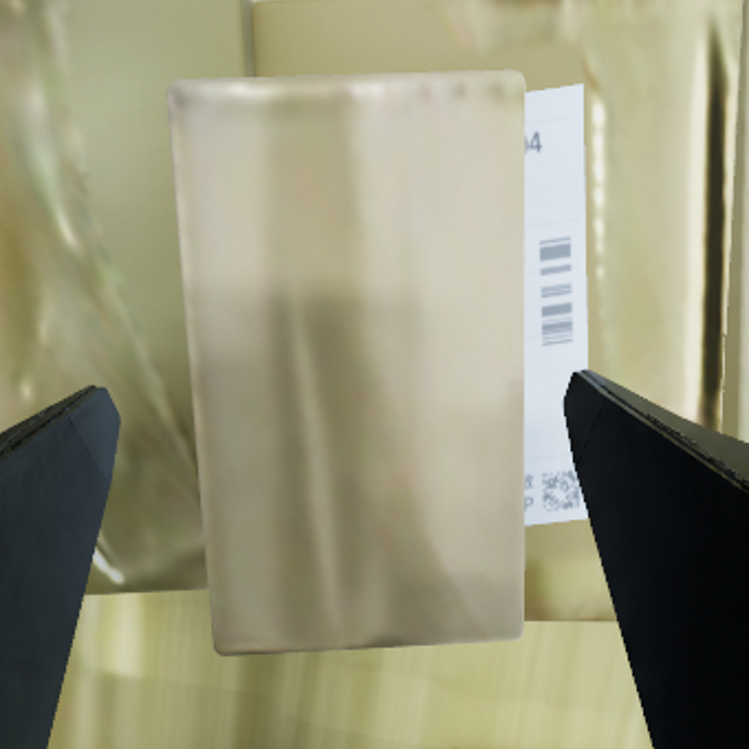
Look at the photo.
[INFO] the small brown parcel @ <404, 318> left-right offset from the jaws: right 1.4 cm
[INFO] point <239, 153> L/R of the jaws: left
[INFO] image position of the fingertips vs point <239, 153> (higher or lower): lower
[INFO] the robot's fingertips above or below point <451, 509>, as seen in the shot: above
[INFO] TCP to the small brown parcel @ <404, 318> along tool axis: 2.8 cm
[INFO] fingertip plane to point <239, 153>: 5.1 cm
